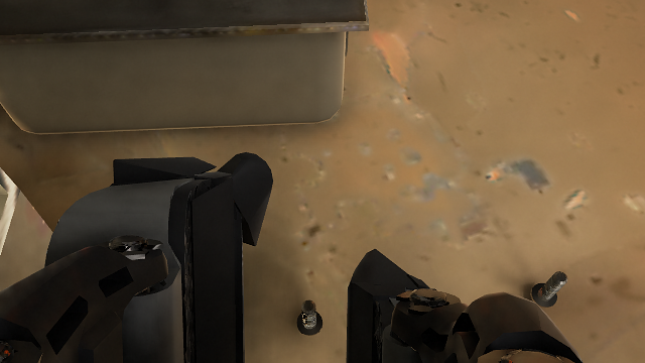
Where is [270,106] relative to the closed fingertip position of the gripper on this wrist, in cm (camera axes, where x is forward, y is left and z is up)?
(3.7, 1.2, 4.7)

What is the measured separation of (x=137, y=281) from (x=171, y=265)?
1.4 centimetres

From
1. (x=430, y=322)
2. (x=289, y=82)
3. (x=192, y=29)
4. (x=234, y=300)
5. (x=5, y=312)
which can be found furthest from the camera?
(x=289, y=82)

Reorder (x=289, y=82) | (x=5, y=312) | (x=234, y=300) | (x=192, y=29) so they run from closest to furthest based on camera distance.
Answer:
1. (x=5, y=312)
2. (x=234, y=300)
3. (x=192, y=29)
4. (x=289, y=82)

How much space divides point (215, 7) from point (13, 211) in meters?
0.066

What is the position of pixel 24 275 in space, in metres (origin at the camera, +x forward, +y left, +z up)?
(0.131, 0.068, -0.022)

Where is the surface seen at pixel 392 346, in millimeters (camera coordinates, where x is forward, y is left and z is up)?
(77, -9, -22)

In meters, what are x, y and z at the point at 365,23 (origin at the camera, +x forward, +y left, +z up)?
(0.140, -0.010, 0.038)

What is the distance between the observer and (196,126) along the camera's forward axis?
0.580ft

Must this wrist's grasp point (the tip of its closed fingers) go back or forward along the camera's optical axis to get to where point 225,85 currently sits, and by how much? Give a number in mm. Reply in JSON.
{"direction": "forward", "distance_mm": 28}

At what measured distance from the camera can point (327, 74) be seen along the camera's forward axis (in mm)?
160

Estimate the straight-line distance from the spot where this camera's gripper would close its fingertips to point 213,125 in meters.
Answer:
0.068

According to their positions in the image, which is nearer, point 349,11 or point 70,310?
point 70,310

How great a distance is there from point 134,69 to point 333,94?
0.182ft

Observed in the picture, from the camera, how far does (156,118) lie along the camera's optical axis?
0.172 meters

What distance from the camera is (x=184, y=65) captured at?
15.3cm

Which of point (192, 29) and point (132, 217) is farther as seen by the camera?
point (192, 29)

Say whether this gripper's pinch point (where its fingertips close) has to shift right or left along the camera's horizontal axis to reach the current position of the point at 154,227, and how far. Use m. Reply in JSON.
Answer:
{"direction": "left", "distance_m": 0.022}

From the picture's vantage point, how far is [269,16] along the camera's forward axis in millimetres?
141

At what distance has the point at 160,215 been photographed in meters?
0.087

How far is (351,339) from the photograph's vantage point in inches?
4.40

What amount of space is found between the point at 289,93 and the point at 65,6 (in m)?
0.062

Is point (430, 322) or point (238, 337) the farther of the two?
point (238, 337)

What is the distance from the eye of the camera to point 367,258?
0.124 meters

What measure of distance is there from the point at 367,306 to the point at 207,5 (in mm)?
85

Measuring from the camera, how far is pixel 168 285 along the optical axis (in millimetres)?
77

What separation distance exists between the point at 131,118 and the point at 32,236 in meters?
0.050
